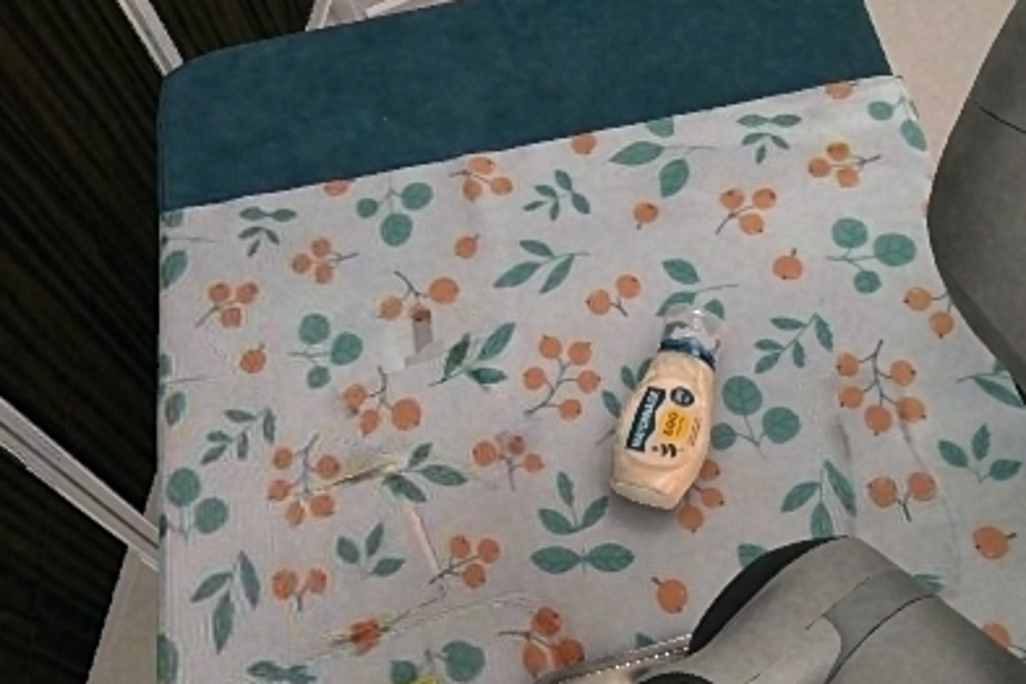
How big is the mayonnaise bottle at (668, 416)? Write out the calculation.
True span ≈ 13.4 cm
Edges: (640, 503), (693, 344)
Span in pixels = √((693 − 640)² + (503 − 344)²) = 168 px
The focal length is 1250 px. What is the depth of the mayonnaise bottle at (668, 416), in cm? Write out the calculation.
Depth = focal length × true span ÷ span in pixels = 1250 × 13.4 ÷ 168 = 99.7 cm
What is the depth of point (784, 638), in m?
0.544
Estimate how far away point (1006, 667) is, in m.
0.523
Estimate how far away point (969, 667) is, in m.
0.520
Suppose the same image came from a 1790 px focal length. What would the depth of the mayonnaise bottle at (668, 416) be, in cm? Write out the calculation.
Depth = focal length × true span ÷ span in pixels = 1790 × 13.4 ÷ 168 = 142.8 cm
